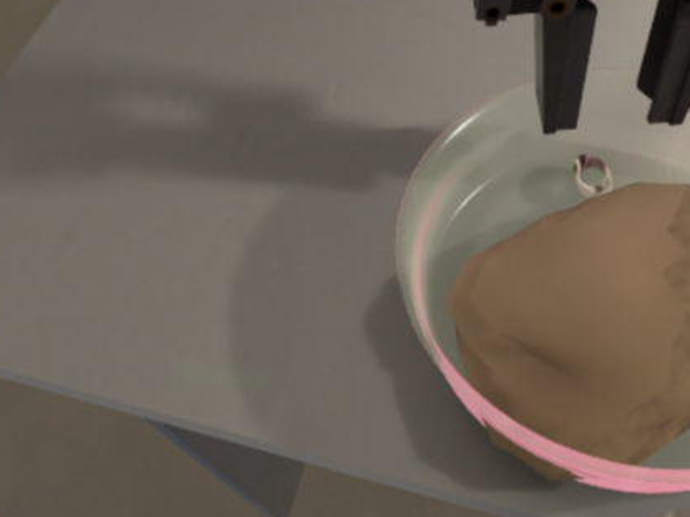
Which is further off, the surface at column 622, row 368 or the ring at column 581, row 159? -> the ring at column 581, row 159
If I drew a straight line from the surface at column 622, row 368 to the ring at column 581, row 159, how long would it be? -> about 10.2 cm
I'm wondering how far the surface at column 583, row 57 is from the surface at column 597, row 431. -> about 12.5 cm
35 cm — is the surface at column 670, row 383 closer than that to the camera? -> yes
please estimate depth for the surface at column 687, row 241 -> about 25.7 cm
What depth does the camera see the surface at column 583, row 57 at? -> about 22.7 cm
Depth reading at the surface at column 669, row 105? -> about 24.5 cm
